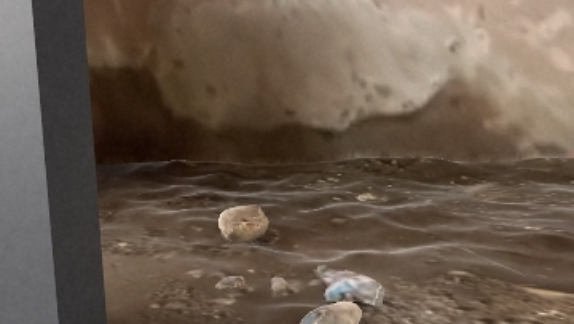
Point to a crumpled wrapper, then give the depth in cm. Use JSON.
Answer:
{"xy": [346, 280], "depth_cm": 33.7}

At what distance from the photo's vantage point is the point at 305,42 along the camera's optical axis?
2.159 ft

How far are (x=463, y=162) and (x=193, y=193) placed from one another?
29.7cm

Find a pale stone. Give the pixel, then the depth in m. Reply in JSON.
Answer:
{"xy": [251, 221], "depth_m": 0.429}

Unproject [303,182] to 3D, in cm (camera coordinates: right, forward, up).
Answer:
(1.6, 62.4, -2.1)

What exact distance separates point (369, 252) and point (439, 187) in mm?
223

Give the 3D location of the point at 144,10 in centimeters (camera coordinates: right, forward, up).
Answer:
(-16.5, 65.4, 17.5)

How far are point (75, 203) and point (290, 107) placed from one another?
0.436 m

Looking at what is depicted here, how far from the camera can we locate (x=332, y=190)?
23.26 inches

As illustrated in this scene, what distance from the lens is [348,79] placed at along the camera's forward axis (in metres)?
0.661

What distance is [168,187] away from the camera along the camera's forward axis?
1.982ft

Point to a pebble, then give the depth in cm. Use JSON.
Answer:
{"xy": [326, 318], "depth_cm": 27.7}

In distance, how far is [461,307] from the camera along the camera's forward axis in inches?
12.63

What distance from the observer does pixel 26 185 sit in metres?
0.231

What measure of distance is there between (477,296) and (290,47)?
396 millimetres

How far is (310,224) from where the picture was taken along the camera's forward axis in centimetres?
48.4

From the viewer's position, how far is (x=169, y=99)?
0.672 m
